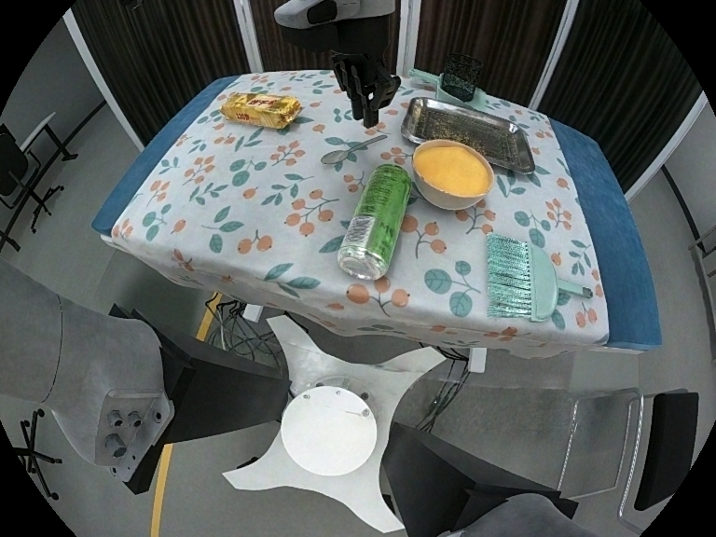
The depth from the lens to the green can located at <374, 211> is 29 centimetres.
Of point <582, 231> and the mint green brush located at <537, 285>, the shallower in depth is the mint green brush located at <537, 285>.
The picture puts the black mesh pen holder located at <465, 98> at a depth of 51 centimetres.
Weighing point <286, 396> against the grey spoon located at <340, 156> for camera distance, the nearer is the grey spoon located at <340, 156>.
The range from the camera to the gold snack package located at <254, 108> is 42 centimetres.
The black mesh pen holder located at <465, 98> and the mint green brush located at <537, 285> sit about 48 centimetres from each other.
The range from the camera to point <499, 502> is 17 centimetres.
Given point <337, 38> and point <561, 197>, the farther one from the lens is point <561, 197>.
